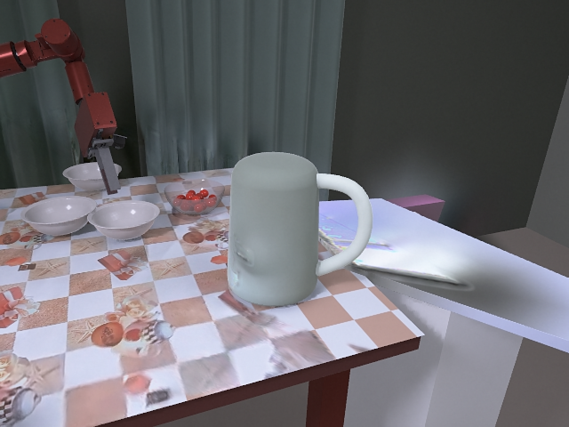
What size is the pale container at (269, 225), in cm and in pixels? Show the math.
Actual size: about 22.1 cm
Edge pixels: (297, 302), (303, 157)
Size in the image = sqrt((303 - 297)^2 + (302 - 157)^2) = 145 px
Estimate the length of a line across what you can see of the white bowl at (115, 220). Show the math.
Actual size: about 12.4 cm
Edge pixels: (88, 220), (154, 220)
Size in the image = 154 - 88 = 66 px
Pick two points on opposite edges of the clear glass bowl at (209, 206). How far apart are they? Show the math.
Actual size: about 11.8 cm
Edge pixels: (166, 197), (222, 197)
Size in the image = 222 - 166 = 56 px
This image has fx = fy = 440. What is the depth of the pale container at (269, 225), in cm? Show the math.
Depth = focal length * actual size / size in the image = 440 * 22.1 / 145 = 67.1 cm
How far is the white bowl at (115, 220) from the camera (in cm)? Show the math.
Depth = focal length * actual size / size in the image = 440 * 12.4 / 66 = 82.7 cm
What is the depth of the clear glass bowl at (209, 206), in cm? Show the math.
Depth = focal length * actual size / size in the image = 440 * 11.8 / 56 = 92.7 cm
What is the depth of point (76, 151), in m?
1.421
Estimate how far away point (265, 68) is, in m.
1.547
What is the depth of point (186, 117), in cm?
149.6
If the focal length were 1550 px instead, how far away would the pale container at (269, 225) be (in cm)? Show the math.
Depth = focal length * actual size / size in the image = 1550 * 22.1 / 145 = 236.2 cm
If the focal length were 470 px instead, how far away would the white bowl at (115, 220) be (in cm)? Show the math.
Depth = focal length * actual size / size in the image = 470 * 12.4 / 66 = 88.3 cm
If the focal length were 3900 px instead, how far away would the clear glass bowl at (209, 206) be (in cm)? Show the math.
Depth = focal length * actual size / size in the image = 3900 * 11.8 / 56 = 821.8 cm
